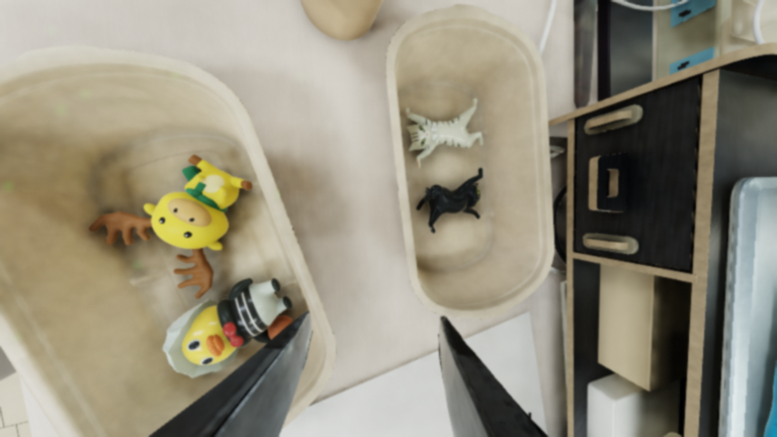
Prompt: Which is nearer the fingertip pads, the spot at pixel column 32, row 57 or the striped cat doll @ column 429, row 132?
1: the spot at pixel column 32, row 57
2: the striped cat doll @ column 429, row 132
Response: 2

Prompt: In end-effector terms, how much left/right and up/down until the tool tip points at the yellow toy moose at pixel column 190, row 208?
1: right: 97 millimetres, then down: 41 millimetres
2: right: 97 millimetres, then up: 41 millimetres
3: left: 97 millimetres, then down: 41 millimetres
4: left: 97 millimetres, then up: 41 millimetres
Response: 4

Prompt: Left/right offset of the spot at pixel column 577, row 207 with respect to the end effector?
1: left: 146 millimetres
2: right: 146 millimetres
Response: 2

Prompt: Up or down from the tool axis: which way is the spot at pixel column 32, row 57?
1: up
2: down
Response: 1

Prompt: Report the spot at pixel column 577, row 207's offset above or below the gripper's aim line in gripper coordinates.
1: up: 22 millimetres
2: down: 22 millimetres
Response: 1

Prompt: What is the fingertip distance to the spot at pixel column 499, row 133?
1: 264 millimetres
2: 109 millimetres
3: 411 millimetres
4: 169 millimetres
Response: 4

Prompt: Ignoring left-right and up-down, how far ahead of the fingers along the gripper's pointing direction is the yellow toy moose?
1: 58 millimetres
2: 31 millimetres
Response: 2

